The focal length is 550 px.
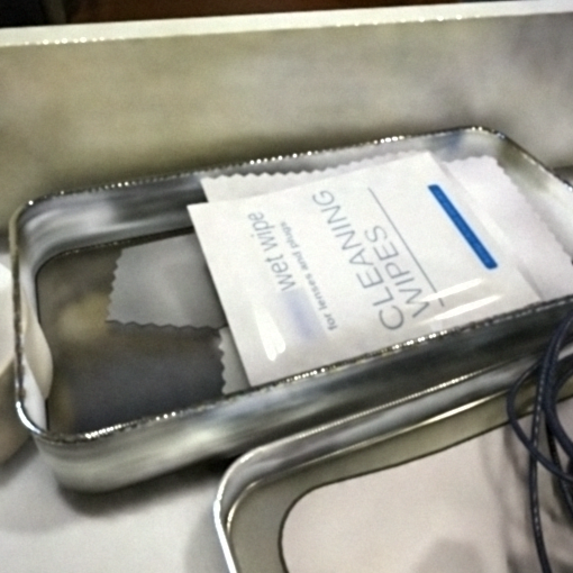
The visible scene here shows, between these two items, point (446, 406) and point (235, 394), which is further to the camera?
point (446, 406)

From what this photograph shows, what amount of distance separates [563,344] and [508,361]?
0.014 m

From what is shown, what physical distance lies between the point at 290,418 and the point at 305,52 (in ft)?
0.336

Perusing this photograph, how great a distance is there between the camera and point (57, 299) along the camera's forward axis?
0.494ft

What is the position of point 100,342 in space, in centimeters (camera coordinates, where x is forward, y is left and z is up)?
(14.0, 4.7, -1.4)

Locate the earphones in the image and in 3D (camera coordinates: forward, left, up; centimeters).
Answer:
[546, 376], at (12.2, -5.7, -2.0)

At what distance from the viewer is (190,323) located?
14.3 centimetres

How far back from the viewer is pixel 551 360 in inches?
4.83

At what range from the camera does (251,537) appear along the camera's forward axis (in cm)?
10.6

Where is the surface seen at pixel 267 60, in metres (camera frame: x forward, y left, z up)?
(0.156, 0.005, 0.064)

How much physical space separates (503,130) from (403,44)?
2.15 inches

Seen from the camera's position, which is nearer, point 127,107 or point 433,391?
point 433,391

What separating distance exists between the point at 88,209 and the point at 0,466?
0.239ft

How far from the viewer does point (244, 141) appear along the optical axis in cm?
17.1

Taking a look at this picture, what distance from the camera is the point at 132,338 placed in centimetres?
14.1

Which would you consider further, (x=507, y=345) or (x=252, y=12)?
(x=252, y=12)

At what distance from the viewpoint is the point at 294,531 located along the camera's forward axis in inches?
4.18

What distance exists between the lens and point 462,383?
0.124 m
